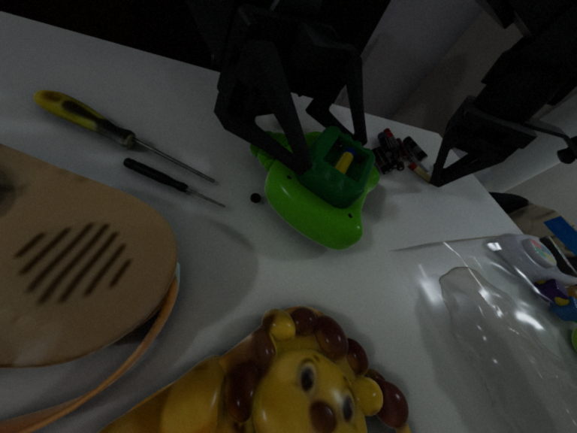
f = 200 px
Distance of the small black screwdriver near 153,173 from the lens? Round it.
About 0.15 m from the camera.

Say how far pixel 267,323 is from the small black screwdriver near 153,173. Round it.
Just about 0.14 m.

Estimate the distance between the camera and pixel 267,323. Round it.
0.12 m or so.

Please tell me the depth of pixel 245,25 as seen from the camera. Round it.
Looks like 0.12 m.

between pixel 191,24 and pixel 236,406 which is further from camera
Pixel 191,24 is more distant.

Find the distance between pixel 13,334 and the camera. Round it.
About 0.07 m.

In this picture, how far from the camera is pixel 139,42? Round it.
About 0.94 m from the camera.

